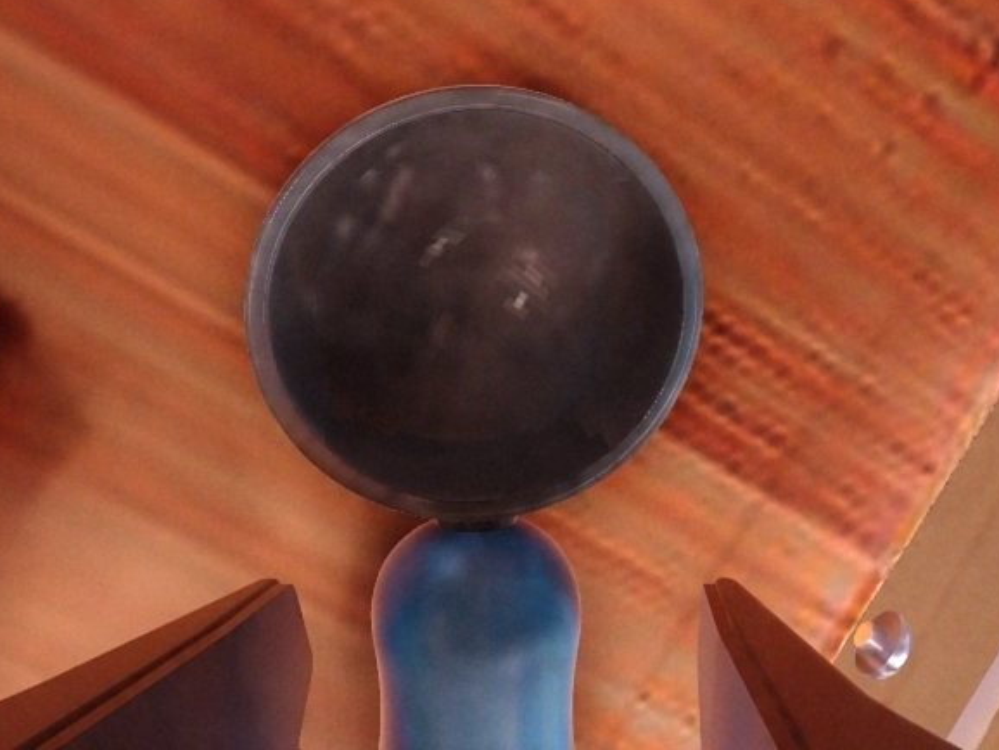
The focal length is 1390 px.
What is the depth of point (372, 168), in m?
0.117
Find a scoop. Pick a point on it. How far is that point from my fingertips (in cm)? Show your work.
Where the fingertips would meet: pixel (501, 616), depth ≈ 11.6 cm
Scoop: pixel (469, 246), depth ≈ 12.6 cm
Forward = object depth − fingertip depth = 12.6 − 11.6 = 1.0 cm
Right of the fingertips ≈ -0.4 cm
Down from the fingertips ≈ -3.2 cm
Straight-line distance = √(forward² + right² + down²) = √(1.0² + (-0.4)² + (-3.2)²) = 3.4 cm
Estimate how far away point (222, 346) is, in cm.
12.5
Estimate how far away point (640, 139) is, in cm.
13.1
